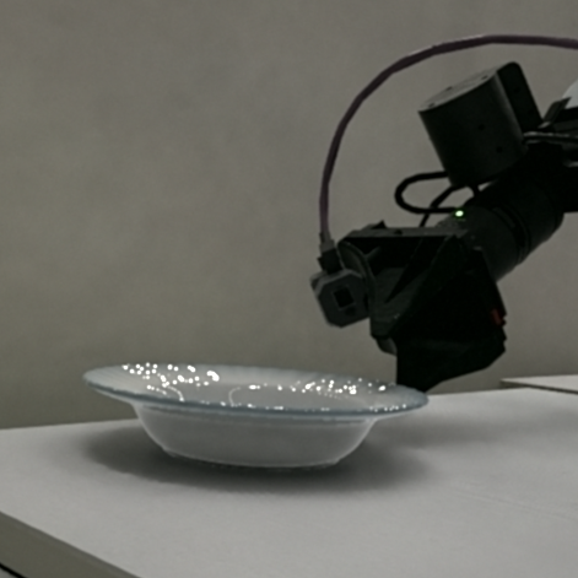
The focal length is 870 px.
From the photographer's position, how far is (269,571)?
10.56 inches

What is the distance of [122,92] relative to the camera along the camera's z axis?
64.6 cm

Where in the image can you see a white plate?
(303, 428)

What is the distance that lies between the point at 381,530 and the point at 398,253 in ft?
0.868

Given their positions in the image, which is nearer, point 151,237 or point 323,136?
point 151,237

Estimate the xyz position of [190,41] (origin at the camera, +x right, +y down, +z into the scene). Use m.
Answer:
(-0.079, -0.198, 0.704)

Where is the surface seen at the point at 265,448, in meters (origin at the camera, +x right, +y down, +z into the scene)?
(-0.011, 0.074, 0.403)

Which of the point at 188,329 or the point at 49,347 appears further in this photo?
the point at 188,329

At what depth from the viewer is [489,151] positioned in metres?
0.587

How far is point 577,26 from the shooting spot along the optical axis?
4.053 ft

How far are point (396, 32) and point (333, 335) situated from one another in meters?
0.345

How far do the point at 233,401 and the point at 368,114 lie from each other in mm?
434

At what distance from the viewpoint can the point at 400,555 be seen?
296 millimetres

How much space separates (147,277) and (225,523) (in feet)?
1.119

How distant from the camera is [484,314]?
1.784 feet

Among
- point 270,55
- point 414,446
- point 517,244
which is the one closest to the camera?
point 414,446

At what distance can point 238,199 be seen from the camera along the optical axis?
0.716 m

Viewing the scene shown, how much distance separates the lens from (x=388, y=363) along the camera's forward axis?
0.824m
